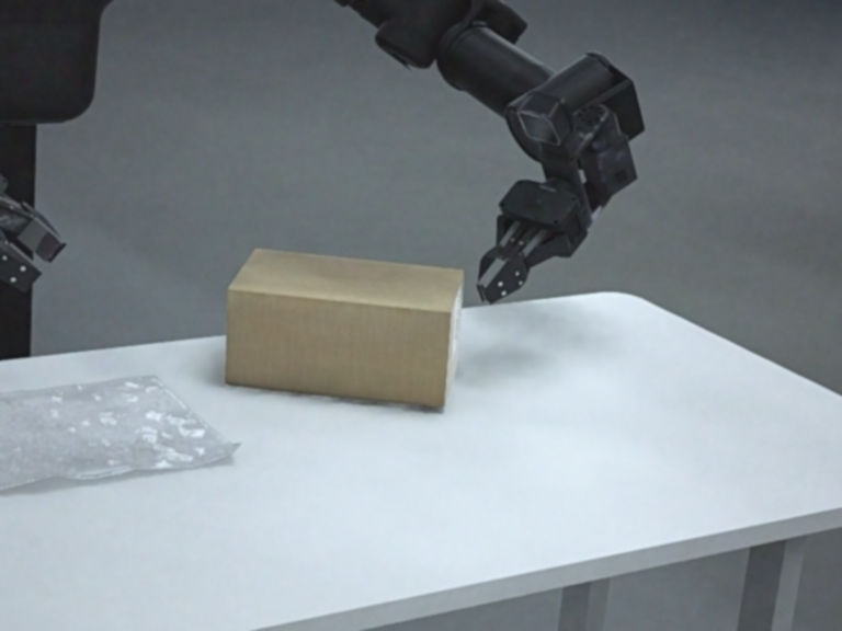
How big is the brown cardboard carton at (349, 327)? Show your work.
Real span ≈ 23.1 cm
Endpoints: (227, 315), (459, 339)
Span in pixels = √((459 − 227)² + (339 − 315)²) = 233 px
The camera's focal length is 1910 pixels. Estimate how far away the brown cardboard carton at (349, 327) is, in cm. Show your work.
Distance = focal length × real span / span in pixels = 1910 × 23.1 / 233 = 189.4 cm
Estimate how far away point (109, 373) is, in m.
1.914
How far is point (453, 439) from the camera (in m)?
1.831
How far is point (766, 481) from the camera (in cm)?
180.6
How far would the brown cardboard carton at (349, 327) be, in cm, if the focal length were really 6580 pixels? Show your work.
Distance = focal length × real span / span in pixels = 6580 × 23.1 / 233 = 652.4 cm
